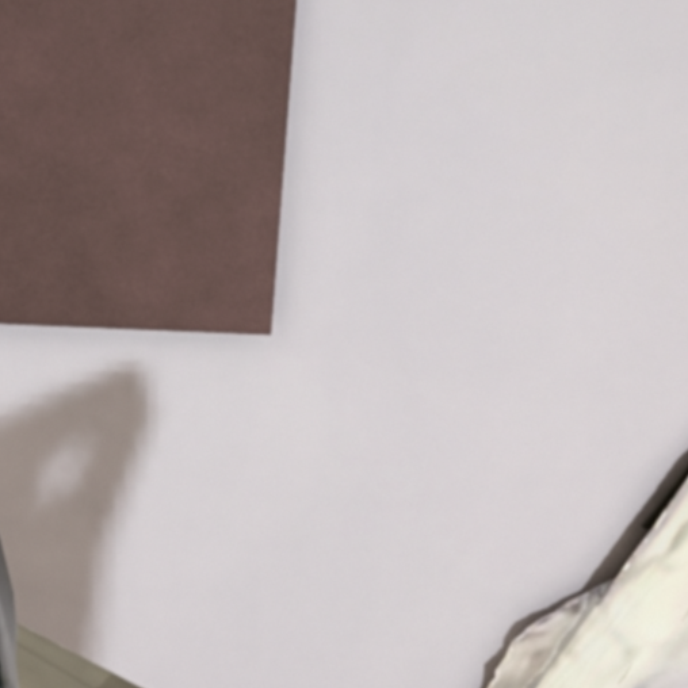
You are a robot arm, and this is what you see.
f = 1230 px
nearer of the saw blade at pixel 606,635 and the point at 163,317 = point at 163,317
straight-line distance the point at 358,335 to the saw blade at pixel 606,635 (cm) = 10
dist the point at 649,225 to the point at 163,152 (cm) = 10
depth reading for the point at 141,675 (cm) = 30
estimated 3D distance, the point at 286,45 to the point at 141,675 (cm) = 16
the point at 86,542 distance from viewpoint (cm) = 28
